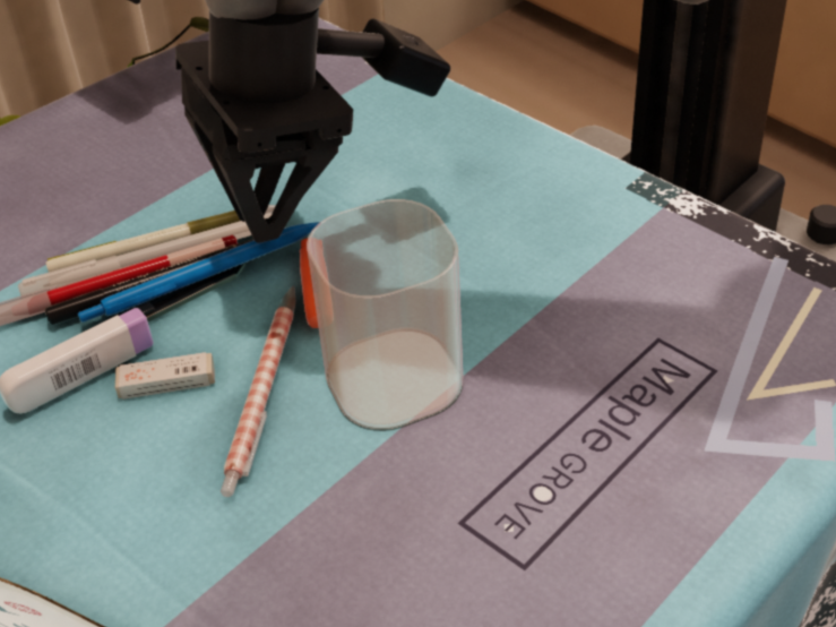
> Hey, how wide's the clear plastic pen cup @ (372, 378)?
(a) 75 millimeters (b) 151 millimeters
a
> For the clear plastic pen cup @ (372, 378) and the white pen @ (158, 249), which is farther from the camera?
(a) the white pen (b) the clear plastic pen cup
a
> How much does the clear plastic pen cup @ (372, 378) measure along its longest side?
(a) 252 millimeters (b) 118 millimeters
b
